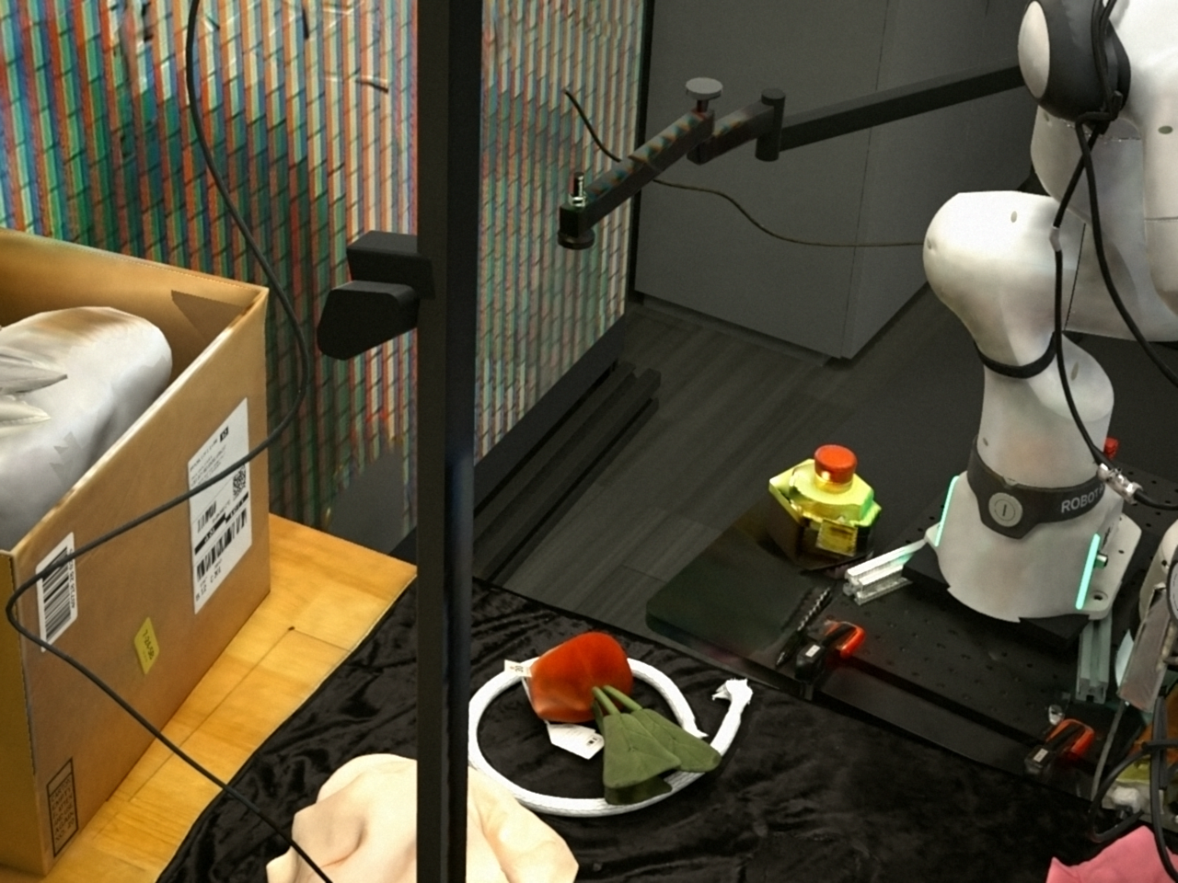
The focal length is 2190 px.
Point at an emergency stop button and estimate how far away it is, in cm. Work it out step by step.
Pixel: (845, 513)
Endpoints: (779, 547), (870, 488)
Size in pixels = √((870 - 779)² + (547 - 488)²) = 108 px
Physical size ≈ 10.9 cm
Distance from the camera = focal length × physical size / size in pixels = 2190 × 10.9 / 108 = 221.0 cm
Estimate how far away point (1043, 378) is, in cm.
187.9
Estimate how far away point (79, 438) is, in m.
1.66
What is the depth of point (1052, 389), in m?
1.88
